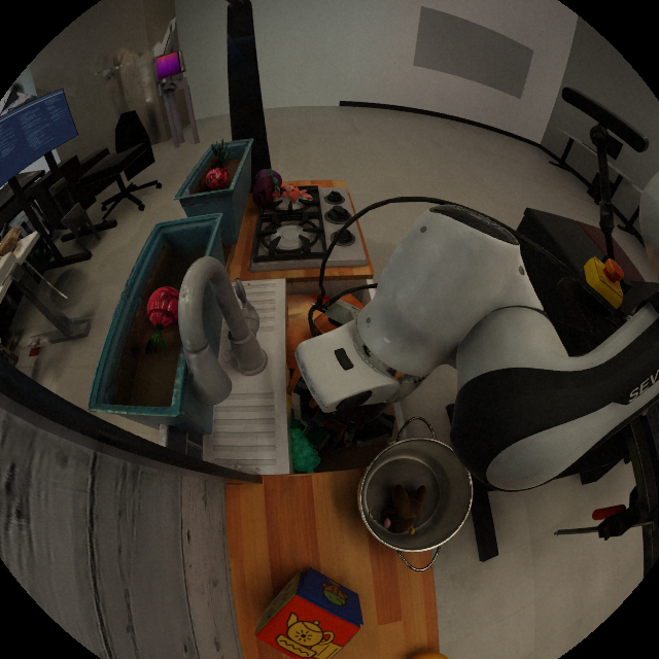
Of the plush cube at (305, 622) and the brown toy at (411, 505), which one is farther from the camera? Reply in plain English.
The brown toy is more distant.
Find the difference in distance from the camera, the green toy at (301, 444) versus the spot at pixel (200, 565). Reply in plain English.
Depth difference is 215 mm.
Quick one: the red radish at (212, 179) or the faucet spout at (210, 376), which is farther out from the camera? Reply in plain English.
The red radish, I'd say.
Is it the spot at pixel (107, 311) or the spot at pixel (108, 348) that's closer to the camera? Reply in plain English.
Looks like the spot at pixel (108, 348).
i need the depth for the spot at pixel (270, 522)
Reply in plain English.
270 mm or so.
